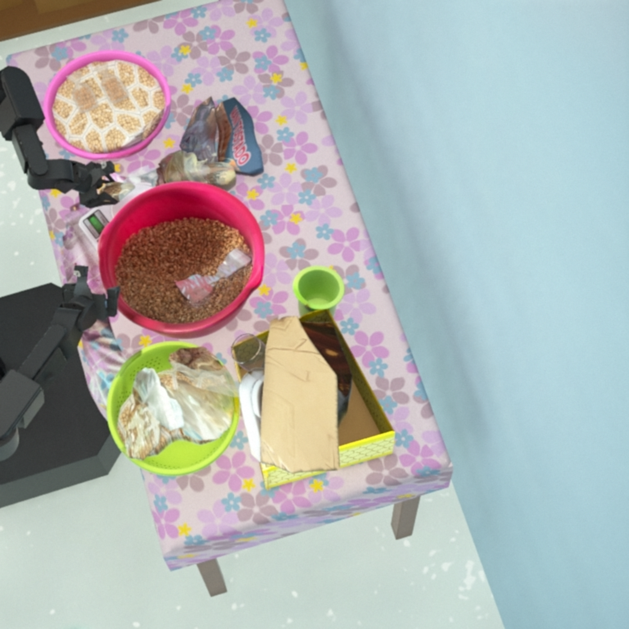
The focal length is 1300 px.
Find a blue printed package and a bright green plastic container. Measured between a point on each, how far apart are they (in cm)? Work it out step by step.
Blue printed package: pixel (239, 143), depth ≈ 356.6 cm
Bright green plastic container: pixel (319, 283), depth ≈ 337.0 cm
Difference in the image plane ≈ 44.6 cm
Depth difference = 356.6 - 337.0 = 19.6 cm
Distance = √(difference in the image plane² + depth difference²) = √(44.6² + 19.6²) = 48.7 cm
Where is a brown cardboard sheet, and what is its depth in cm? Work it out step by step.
Pixel: (301, 397)
Edge pixels: (300, 322), (300, 472)
Size in the image = 472 - 322 = 150 px
Physical size ≈ 36.7 cm
Distance = focal length · physical size / size in the image = 1300 · 36.7 / 150 = 318.1 cm
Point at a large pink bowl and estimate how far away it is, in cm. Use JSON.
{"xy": [132, 217], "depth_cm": 337.7}
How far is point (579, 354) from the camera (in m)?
2.416
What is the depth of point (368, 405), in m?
3.294
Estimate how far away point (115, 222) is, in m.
3.335
